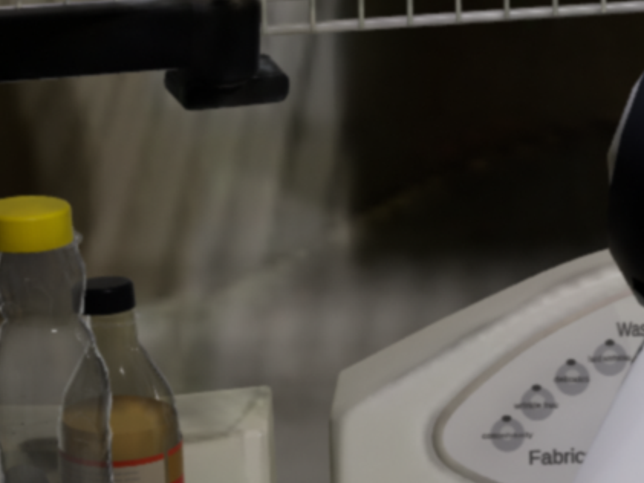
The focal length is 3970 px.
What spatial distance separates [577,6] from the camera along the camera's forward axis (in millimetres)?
2058

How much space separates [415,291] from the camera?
2432 mm

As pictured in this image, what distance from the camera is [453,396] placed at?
2092mm

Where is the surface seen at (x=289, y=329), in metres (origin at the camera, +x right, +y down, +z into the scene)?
(-0.020, 0.054, 2.436)

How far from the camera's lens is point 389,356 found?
2155mm

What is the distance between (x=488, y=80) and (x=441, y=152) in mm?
53

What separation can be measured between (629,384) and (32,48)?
528mm

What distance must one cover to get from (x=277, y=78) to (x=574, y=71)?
93.1 centimetres

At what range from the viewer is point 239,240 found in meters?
2.420

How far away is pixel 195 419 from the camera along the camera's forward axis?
7.007ft

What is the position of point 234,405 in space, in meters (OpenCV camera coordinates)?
(-0.047, 0.089, 2.155)

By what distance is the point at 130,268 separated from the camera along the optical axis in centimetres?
242.2

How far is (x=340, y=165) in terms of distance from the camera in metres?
2.410

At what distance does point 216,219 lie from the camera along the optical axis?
7.927ft

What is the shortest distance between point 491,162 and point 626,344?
1.122 feet

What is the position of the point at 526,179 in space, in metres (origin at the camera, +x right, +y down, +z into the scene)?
(0.125, -0.038, 2.416)
